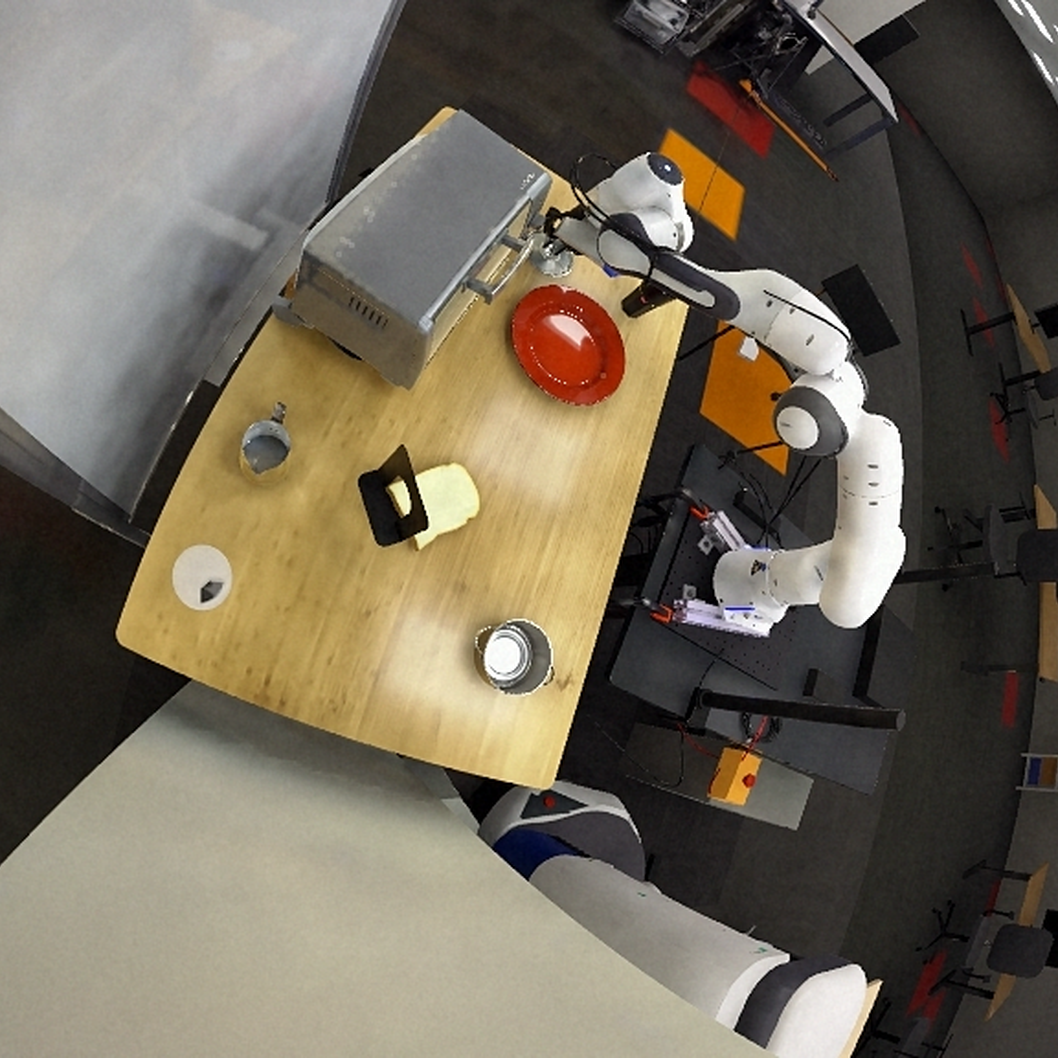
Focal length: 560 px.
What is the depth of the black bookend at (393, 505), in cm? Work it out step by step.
True size ~ 11.5 cm
Edge pixels: (382, 466), (404, 539)
Apparent size = sqrt((404 - 382)**2 + (539 - 466)**2) = 76 px
Distance = focal length * true size / apparent size = 560 * 11.5 / 76 = 84.7 cm
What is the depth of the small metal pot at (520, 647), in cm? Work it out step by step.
True size ~ 12.5 cm
Edge pixels: (510, 620), (516, 695)
Apparent size = sqrt((516 - 510)**2 + (695 - 620)**2) = 75 px
Distance = focal length * true size / apparent size = 560 * 12.5 / 75 = 93.3 cm
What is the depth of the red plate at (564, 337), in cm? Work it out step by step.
True size ~ 25.8 cm
Edge pixels: (521, 298), (615, 392)
Apparent size = sqrt((615 - 521)**2 + (392 - 298)**2) = 133 px
Distance = focal length * true size / apparent size = 560 * 25.8 / 133 = 108.6 cm
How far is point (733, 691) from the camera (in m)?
1.257
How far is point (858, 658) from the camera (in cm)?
157.5
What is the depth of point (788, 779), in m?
1.693
